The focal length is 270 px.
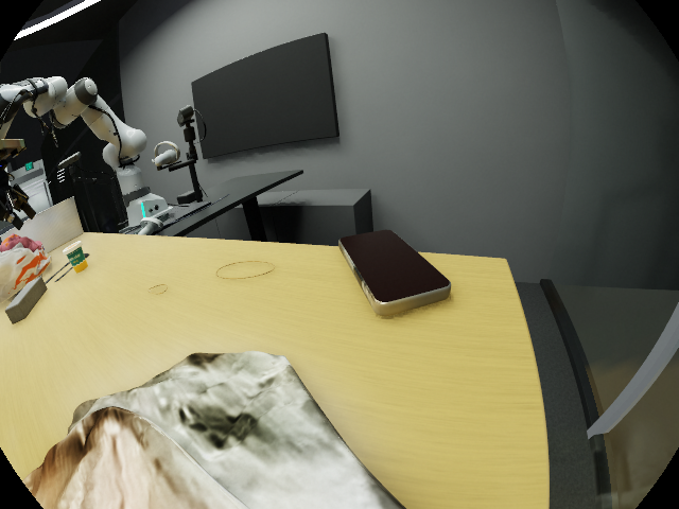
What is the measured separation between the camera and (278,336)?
207 mm

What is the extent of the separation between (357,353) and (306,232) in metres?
1.635

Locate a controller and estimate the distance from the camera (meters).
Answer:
(161,160), 0.665 meters

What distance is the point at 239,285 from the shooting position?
28.5 cm

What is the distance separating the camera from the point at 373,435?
0.125m

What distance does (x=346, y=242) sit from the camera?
12.80 inches

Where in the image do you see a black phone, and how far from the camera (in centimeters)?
[401, 283], 23.0 centimeters

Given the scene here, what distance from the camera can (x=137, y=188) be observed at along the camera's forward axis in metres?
0.860

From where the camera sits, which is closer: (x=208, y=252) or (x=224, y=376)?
(x=224, y=376)

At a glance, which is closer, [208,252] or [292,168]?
[208,252]

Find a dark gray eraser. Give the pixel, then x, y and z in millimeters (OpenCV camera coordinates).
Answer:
[39, 290], at (-607, 72, 294)

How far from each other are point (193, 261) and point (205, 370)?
238 mm

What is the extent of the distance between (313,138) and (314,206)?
56.2cm

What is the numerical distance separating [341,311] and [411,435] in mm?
126

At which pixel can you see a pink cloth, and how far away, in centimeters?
[34, 247], 40.3 centimeters

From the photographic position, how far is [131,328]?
0.222 metres

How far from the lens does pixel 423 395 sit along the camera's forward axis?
0.144 metres

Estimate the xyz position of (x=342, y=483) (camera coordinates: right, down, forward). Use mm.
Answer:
(1, 89, 78)

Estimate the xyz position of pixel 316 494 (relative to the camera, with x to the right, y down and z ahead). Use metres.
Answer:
(-0.009, 0.092, 0.074)

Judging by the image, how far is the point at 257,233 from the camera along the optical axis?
1.637 meters

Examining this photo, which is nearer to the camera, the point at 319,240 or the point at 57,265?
the point at 57,265
